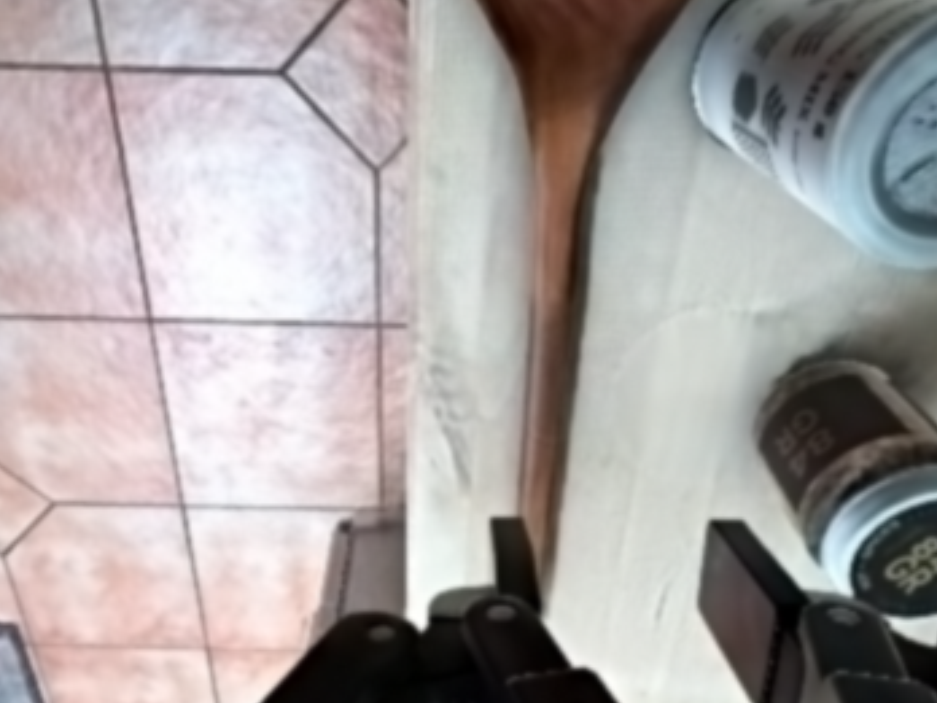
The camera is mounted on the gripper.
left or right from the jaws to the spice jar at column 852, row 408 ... right
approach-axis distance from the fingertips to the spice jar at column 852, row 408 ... 0.109 meters
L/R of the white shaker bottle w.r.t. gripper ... right
